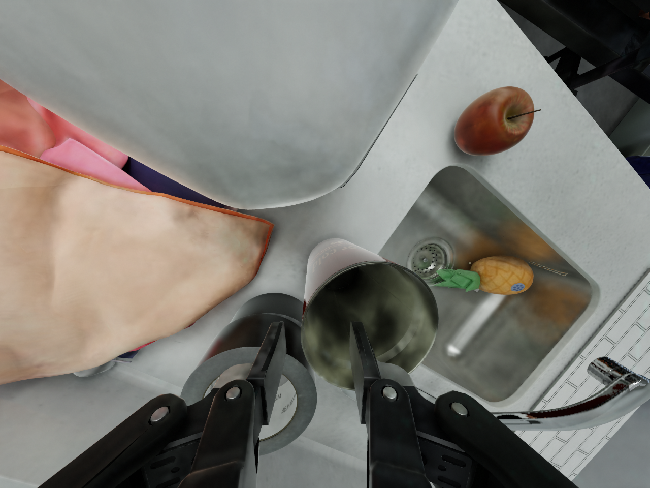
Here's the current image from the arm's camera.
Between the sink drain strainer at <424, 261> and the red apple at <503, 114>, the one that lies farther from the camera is the sink drain strainer.
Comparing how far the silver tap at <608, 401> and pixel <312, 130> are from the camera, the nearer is pixel <312, 130>.
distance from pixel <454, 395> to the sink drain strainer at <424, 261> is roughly 44.6 cm
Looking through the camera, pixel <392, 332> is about 16.0 cm away.
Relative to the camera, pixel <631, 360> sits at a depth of 35.6 cm.
